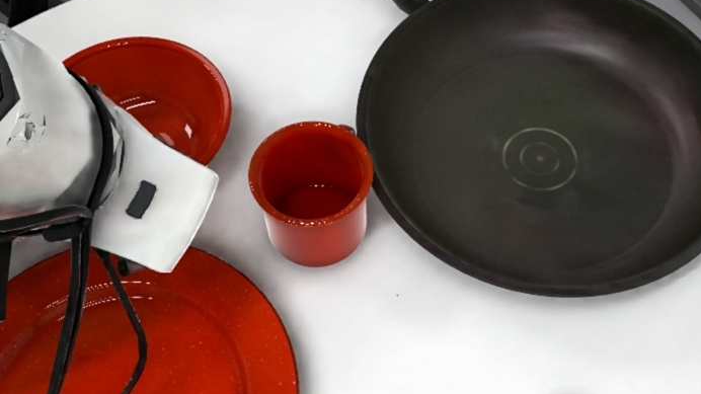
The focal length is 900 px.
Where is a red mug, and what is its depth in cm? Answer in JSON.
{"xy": [300, 181], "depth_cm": 74.5}
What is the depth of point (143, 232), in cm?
48.4
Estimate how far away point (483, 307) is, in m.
0.701
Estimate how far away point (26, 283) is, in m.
0.673
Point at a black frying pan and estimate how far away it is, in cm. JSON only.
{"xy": [582, 131], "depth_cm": 78.0}
